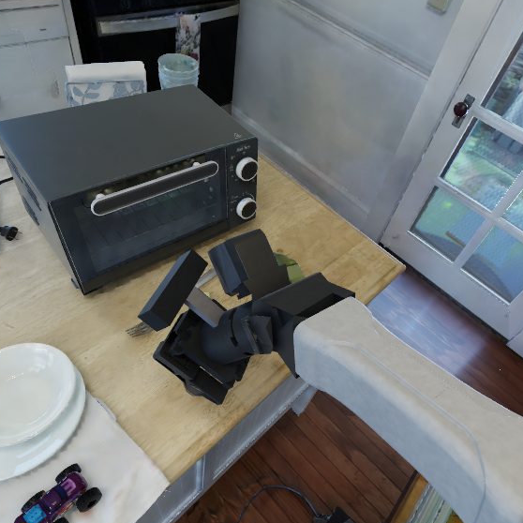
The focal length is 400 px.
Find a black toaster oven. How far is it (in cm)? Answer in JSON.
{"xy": [157, 181], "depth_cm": 59.1}
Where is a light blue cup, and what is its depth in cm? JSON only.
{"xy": [184, 62], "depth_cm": 97.7}
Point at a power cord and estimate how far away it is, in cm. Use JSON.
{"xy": [11, 235], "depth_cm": 71.9}
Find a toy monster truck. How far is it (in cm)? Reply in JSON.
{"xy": [64, 496], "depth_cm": 46.1}
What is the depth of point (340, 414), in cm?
157.9
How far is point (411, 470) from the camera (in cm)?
149.7
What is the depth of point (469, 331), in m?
1.987
